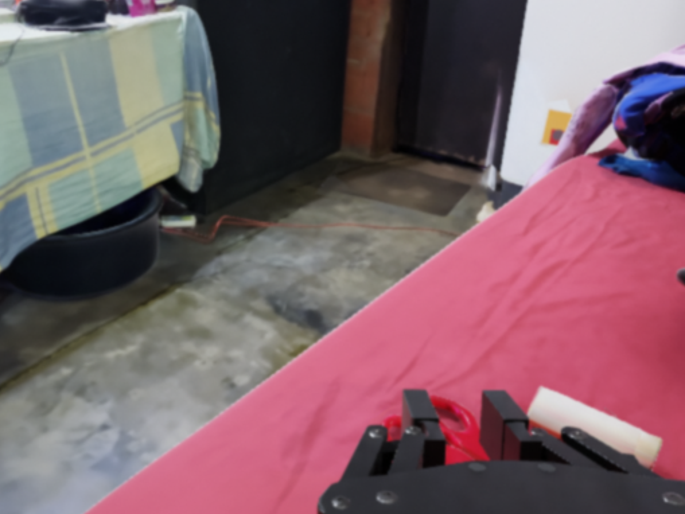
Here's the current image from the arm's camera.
**What's the distance from my viewpoint to the point at (423, 376)?
[1] 123.1cm
[2] 38.6cm
[3] 68.9cm**
[2]

**The point at (425, 304) from the point at (347, 372), distance?
[1] 9.5cm
[2] 6.0cm**
[1]

**the camera and the point at (425, 304) less than 110cm apart?
[1] No
[2] Yes**
[2]

**How far does the point at (568, 213) lie from the point of view of this shot?
[1] 59.0cm
[2] 83.3cm
[3] 117.5cm
[4] 41.8cm**
[1]

**Next: the point at (373, 354) or the point at (647, 219), which is closer to the camera?
[1] the point at (373, 354)
[2] the point at (647, 219)**
[1]

**Depth estimate for the point at (347, 372), please.
[1] 70.4cm
[2] 38.8cm
[3] 21.3cm**
[2]

**Find the depth of the point at (623, 384).
[1] 141.1cm
[2] 38.4cm
[3] 73.6cm
[4] 20.0cm**
[2]

**Determine the distance from the point at (647, 219) to the point at (423, 376).
[1] 53.5cm
[2] 19.5cm
[3] 32.3cm**
[3]

